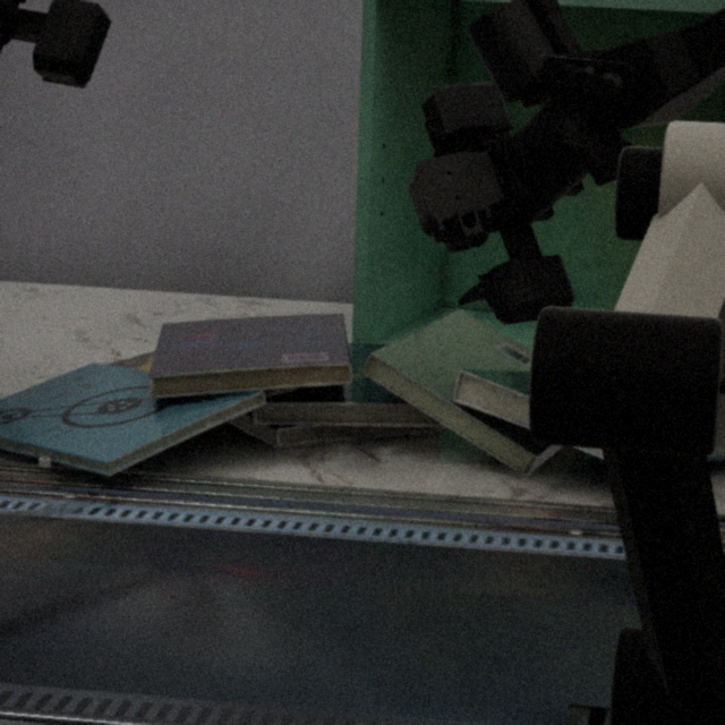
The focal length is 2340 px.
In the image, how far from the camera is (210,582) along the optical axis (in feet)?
4.81

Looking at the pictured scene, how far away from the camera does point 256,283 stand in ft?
8.02

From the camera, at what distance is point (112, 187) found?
2448 millimetres

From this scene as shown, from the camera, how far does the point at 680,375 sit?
715 mm

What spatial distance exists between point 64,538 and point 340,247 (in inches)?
36.20

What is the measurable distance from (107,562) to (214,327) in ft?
1.45

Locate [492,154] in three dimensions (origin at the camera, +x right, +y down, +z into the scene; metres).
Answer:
(0.093, -0.149, 1.679)

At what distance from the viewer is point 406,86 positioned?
2.09m

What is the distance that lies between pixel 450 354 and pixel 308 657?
0.57 meters

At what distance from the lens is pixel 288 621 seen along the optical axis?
1397mm

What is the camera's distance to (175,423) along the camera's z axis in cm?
170.7

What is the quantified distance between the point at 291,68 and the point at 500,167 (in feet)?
2.47

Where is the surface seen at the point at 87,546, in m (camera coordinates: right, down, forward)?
(-0.180, 0.121, 1.537)

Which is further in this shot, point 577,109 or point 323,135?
point 323,135

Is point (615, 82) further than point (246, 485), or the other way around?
point (246, 485)

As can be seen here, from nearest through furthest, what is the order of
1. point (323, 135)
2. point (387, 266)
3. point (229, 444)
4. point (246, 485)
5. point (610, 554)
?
point (610, 554)
point (246, 485)
point (229, 444)
point (387, 266)
point (323, 135)

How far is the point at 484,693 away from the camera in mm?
1284

